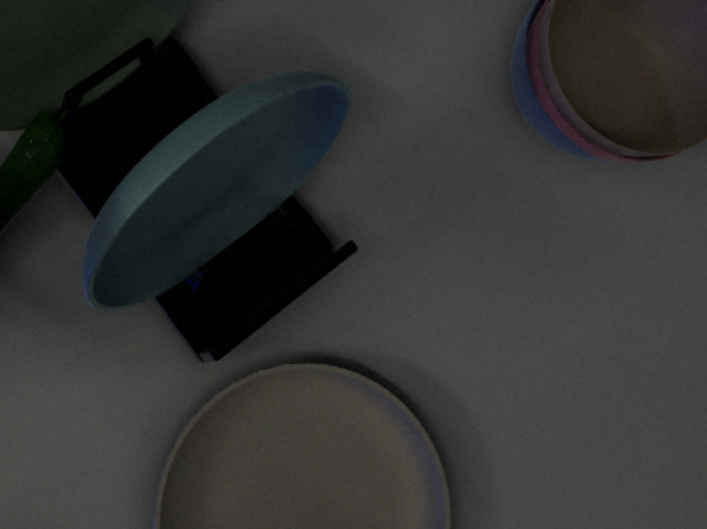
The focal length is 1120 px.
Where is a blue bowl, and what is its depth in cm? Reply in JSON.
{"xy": [555, 134], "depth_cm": 79.0}
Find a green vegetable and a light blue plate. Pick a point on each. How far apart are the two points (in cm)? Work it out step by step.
Green vegetable: at (23, 185), depth ≈ 72.6 cm
Light blue plate: at (209, 180), depth ≈ 71.0 cm
Difference across the image ≈ 12.1 cm
Depth difference = 72.6 − 71.0 = 1.6 cm
Straight-line distance = √(difference across the image² + depth difference²) = √(12.1² + 1.6²) = 12.2 cm
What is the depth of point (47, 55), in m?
0.735
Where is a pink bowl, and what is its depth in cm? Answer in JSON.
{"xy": [534, 54], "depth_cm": 77.2}
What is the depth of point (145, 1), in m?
0.761
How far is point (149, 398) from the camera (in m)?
0.756
